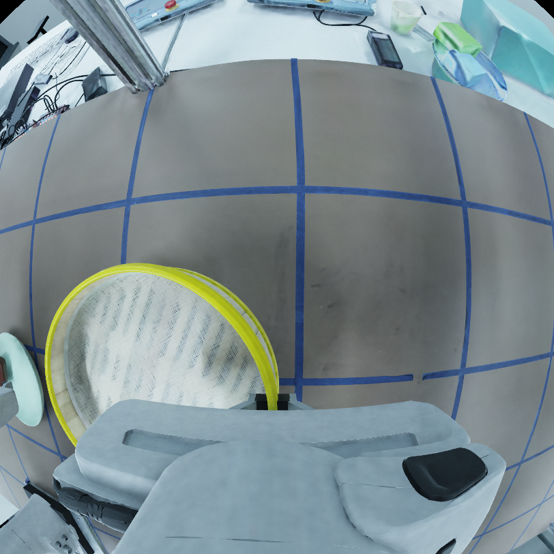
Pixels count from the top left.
> What's the z-distance of the teach pendant @ [182, 4] from the camera? Give it in centimetres.
39.5
> What's the z-distance of the black adapter @ [379, 46] from the camera? Give it in centimetres.
37.3
> What's the z-distance of the green block @ [446, 39] from the camera? Give it in centimetres.
28.7
> What's the z-distance of the light green plate @ [30, 380] from the camera? Give it in centimetres.
33.4
> What's the z-distance of pixel [238, 293] from the camera? Give it in centimetres.
32.0
> What's the z-distance of the cup @ [407, 21] from the camera? Give it in centimetres.
34.4
